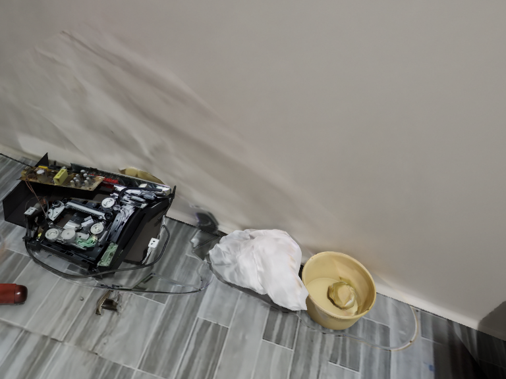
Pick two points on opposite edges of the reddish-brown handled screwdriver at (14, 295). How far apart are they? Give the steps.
Physical size ≈ 3.6 cm
Endpoints: (14, 283), (14, 304)
Size in pixels = 304 - 283 = 21 px
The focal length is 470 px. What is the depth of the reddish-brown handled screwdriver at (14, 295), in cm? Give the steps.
Distance from the camera = focal length * physical size / size in pixels = 470 * 3.6 / 21 = 80.6 cm
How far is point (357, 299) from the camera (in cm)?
103.3
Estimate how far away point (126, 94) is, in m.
0.90
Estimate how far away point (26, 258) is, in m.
0.91
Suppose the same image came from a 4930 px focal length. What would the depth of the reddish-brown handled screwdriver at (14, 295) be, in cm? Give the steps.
Distance from the camera = focal length * physical size / size in pixels = 4930 * 3.6 / 21 = 845.1 cm
